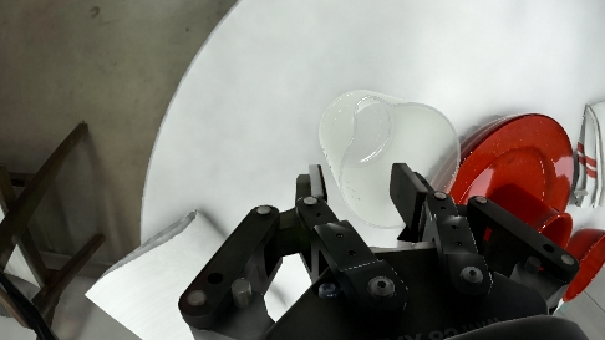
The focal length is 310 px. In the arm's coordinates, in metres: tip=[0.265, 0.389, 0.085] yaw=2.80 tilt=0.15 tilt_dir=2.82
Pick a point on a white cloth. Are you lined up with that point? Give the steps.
White cloth: pixel (603, 155)
Where the gripper would land: (319, 132)
Offset right in the image: about 0.419 m
Offset up in the image: about -0.037 m
Image right, in the arm's axes = (cos(yaw), sin(yaw)) = (cos(2.80), sin(2.80)) = (-0.942, 0.335)
Image up, in the arm's axes = (-sin(yaw), cos(yaw)) = (-0.335, -0.942)
Move = offset right * image right + offset up * image up = 0.419 * (-0.942, 0.335) + (-0.037) * (-0.335, -0.942) = (-0.382, 0.175) m
Target = tip + move = (0.265, 0.389) + (-0.382, 0.175) = (-0.117, 0.564) m
Distance to move = sqrt((-0.382)^2 + 0.175^2) = 0.420 m
Lined up (within 0.02 m)? 0.420 >= 0.02, so no
